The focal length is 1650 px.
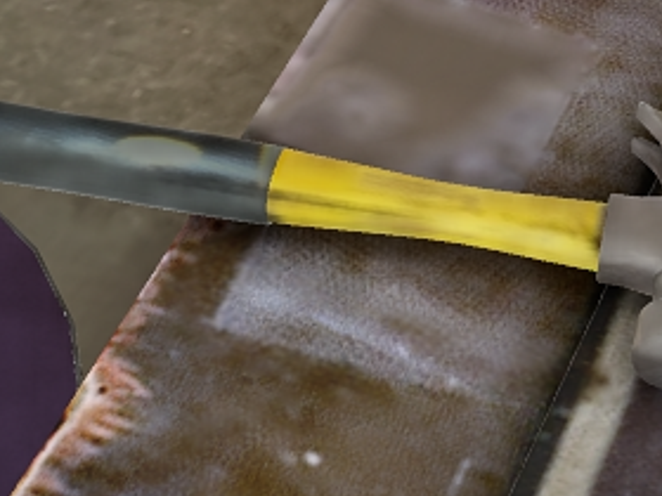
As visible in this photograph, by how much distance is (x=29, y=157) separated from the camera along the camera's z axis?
1.557ft

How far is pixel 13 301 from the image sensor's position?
105.6cm

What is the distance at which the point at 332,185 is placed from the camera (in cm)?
46.2

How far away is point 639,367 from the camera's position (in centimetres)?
42.7

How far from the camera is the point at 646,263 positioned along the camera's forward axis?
1.449ft

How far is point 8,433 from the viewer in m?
0.986

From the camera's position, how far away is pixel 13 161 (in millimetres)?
476

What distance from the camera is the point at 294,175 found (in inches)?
18.29

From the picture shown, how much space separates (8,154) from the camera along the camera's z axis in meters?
0.476
